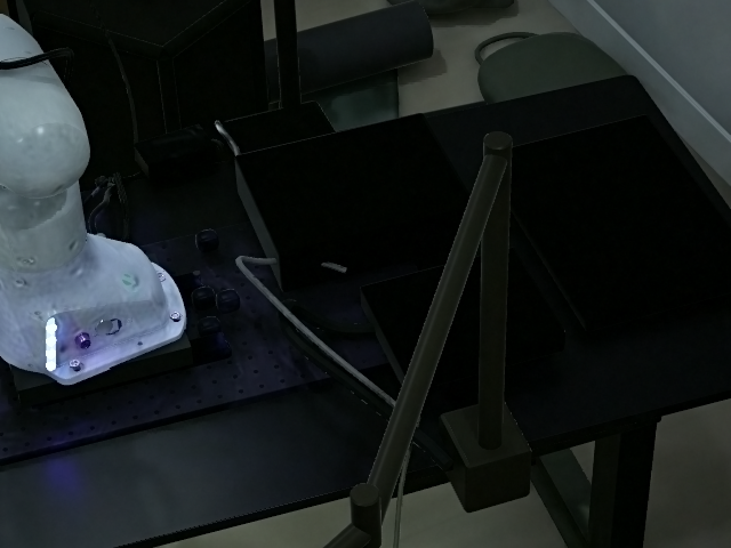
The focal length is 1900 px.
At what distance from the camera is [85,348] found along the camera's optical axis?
7.031 feet

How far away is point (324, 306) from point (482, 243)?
0.435 m

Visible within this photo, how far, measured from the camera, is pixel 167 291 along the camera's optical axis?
2.242 metres

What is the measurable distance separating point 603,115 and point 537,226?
0.276m

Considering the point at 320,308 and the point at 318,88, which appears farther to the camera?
the point at 318,88

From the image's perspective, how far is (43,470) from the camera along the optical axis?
212.9 cm

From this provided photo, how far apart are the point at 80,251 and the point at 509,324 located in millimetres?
504

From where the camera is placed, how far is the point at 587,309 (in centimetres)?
226.8

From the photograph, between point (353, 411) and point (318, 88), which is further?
point (318, 88)

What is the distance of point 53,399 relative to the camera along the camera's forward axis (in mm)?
2163

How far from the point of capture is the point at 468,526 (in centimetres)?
301.5

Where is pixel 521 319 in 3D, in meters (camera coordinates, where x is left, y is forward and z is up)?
(-0.182, 2.221, -0.053)

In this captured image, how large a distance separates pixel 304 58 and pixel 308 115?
3.945 ft

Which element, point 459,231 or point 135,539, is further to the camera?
point 135,539

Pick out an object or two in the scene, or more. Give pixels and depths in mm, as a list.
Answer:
- power brick (171, 147): 2493 mm
- dark cylinder (366, 39): 3772 mm

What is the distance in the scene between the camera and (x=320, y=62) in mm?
3747

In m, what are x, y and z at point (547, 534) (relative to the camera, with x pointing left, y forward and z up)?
(-0.287, 2.999, -0.412)

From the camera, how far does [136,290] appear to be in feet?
7.062
